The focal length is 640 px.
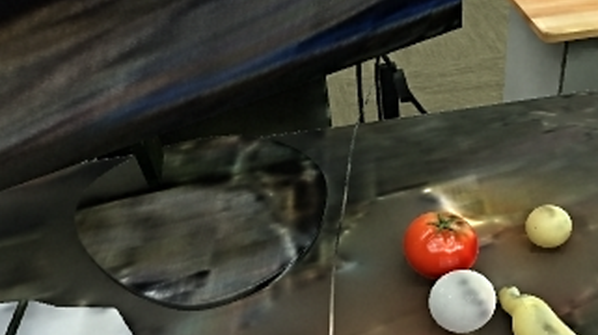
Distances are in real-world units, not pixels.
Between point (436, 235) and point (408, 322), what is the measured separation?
0.232 ft

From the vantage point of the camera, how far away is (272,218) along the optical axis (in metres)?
0.584

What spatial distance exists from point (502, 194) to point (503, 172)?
3.5 cm

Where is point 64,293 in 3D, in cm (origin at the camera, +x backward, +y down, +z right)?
(-55.8, 10.8, -19.7)

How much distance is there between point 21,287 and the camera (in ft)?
1.877

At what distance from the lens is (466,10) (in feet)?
7.197

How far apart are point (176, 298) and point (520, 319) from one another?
27.0cm

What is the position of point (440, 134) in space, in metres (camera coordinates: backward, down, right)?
(-0.671, -0.035, 0.152)

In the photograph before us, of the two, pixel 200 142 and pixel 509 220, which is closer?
pixel 509 220

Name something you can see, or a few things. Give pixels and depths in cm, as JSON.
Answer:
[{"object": "white round toy food", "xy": [474, 308], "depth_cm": 43.1}]

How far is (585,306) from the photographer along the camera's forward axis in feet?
1.505

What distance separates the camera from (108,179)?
2.205ft

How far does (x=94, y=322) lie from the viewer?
0.521 meters

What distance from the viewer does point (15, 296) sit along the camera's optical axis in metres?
0.564

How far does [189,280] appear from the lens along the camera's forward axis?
0.535 meters

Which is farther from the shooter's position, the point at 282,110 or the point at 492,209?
the point at 282,110

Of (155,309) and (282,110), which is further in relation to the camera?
(282,110)

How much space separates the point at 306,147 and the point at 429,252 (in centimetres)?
24.2
